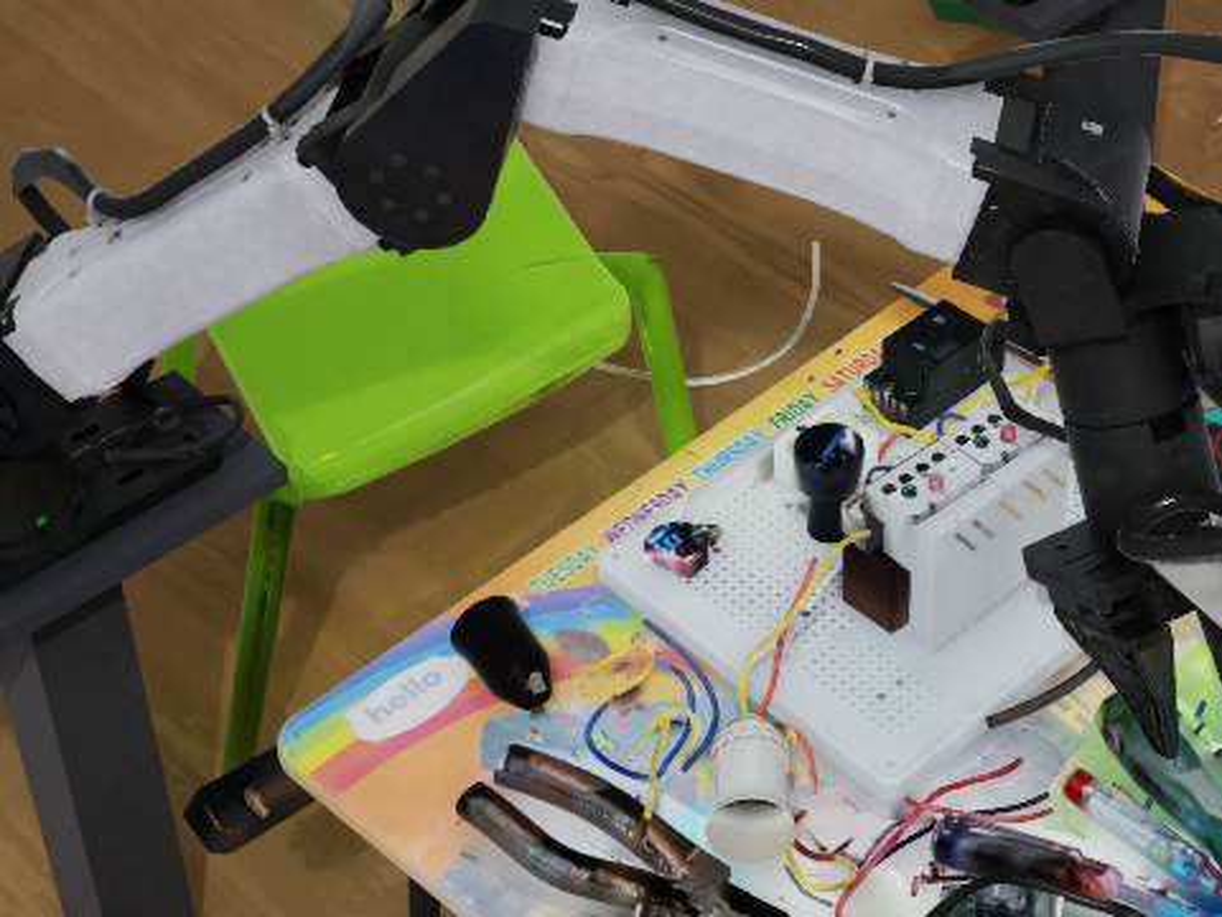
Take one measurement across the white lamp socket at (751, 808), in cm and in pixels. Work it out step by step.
Actual size ≈ 6.7 cm
Edge pixels: (751, 713), (751, 863)
Size in the image = 863 - 713 = 150 px
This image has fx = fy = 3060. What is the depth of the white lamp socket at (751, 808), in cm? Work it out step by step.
Distance = focal length * actual size / size in the image = 3060 * 6.7 / 150 = 136.7 cm
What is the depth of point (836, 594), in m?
1.406
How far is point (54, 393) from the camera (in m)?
1.321
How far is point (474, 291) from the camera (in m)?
1.694
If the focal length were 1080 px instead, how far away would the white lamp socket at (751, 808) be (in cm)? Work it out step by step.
Distance = focal length * actual size / size in the image = 1080 * 6.7 / 150 = 48.2 cm
